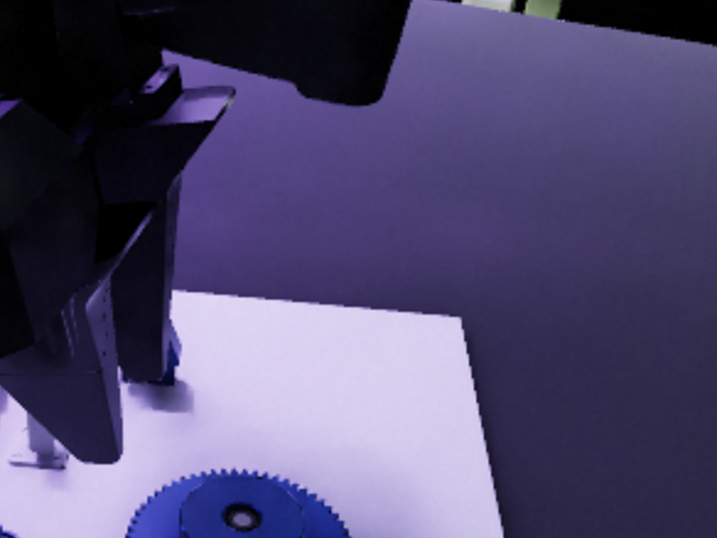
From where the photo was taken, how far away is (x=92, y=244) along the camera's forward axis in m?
0.17

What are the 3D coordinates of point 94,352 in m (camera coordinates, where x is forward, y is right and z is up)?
(0.214, -0.056, -0.018)

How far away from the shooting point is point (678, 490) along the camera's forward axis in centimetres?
34.5

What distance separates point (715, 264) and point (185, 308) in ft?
0.79

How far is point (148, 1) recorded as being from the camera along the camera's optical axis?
0.18 metres

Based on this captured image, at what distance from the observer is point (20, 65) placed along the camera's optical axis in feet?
0.63

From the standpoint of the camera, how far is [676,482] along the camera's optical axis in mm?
348

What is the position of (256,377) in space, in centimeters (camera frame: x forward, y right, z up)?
(35.5, -3.6, -3.7)

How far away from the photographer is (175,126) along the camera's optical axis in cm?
25.0

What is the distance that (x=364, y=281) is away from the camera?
43.4 cm

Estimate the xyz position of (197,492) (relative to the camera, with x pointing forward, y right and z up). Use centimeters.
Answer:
(27.1, -4.3, -6.0)

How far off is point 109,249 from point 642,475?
224mm

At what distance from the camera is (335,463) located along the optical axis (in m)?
0.32

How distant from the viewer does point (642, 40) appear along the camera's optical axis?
30.17 inches
